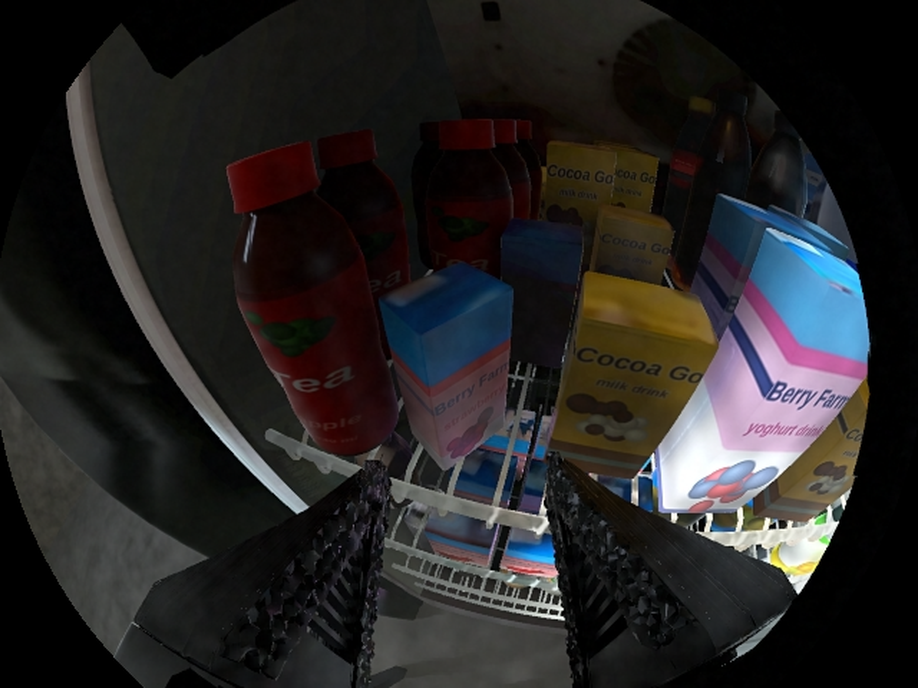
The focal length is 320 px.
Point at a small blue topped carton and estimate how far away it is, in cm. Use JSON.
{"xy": [448, 396], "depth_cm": 11.1}
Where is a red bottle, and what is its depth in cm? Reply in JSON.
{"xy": [336, 396], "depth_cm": 11.6}
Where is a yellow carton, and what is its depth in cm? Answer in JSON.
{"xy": [627, 369], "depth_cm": 9.1}
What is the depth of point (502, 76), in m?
0.252
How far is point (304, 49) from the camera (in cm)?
10.4
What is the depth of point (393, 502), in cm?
25.2
